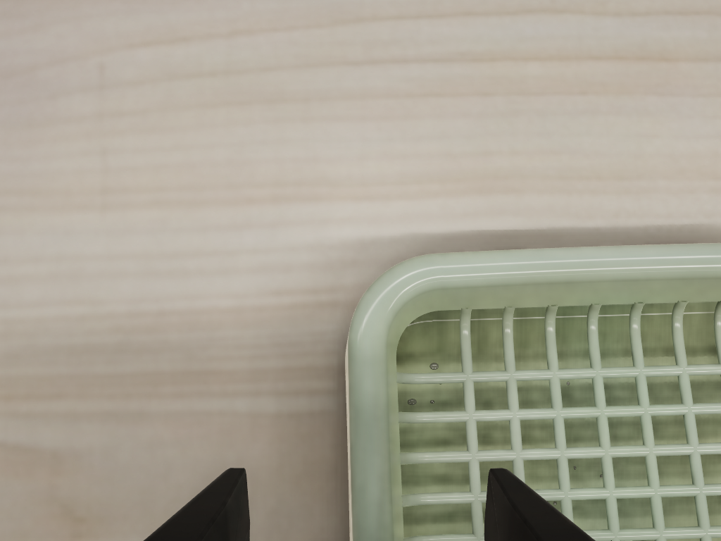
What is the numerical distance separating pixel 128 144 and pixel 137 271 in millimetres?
36

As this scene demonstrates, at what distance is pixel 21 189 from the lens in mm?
193

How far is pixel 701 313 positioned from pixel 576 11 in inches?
3.57

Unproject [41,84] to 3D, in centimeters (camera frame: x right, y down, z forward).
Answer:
(-8.8, -5.2, 20.1)

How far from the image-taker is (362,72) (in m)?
0.201

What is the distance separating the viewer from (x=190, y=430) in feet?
0.584

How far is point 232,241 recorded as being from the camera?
0.190 meters

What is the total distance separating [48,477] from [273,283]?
0.072m

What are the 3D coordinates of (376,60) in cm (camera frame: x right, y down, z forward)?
(0.4, -5.9, 20.2)

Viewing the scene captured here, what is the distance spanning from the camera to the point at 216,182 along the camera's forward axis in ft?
0.635

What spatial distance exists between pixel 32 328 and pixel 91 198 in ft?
0.121

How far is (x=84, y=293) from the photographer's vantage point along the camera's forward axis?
0.186m

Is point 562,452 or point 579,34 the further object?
point 579,34

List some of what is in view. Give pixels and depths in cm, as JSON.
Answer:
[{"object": "light green basket", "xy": [514, 283], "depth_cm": 15.4}]

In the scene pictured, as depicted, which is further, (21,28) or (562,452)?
(21,28)

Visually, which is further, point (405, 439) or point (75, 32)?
point (75, 32)

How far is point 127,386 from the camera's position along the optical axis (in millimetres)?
181

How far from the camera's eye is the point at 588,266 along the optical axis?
15.3cm
